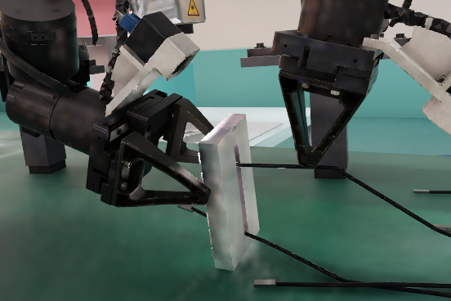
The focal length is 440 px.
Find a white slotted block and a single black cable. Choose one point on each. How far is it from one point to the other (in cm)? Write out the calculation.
White slotted block: at (232, 199), depth ≈ 35.4 cm
Single black cable: at (271, 284), depth ≈ 33.0 cm
Offset in the image plane ≈ 6.7 cm
Depth offset = 35.4 − 33.0 = 2.4 cm
Straight-line distance = √(offset in the image plane² + depth offset²) = √(6.7² + 2.4²) = 7.1 cm
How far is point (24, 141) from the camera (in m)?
0.70
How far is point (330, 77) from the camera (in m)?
0.30
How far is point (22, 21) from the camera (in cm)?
32.7
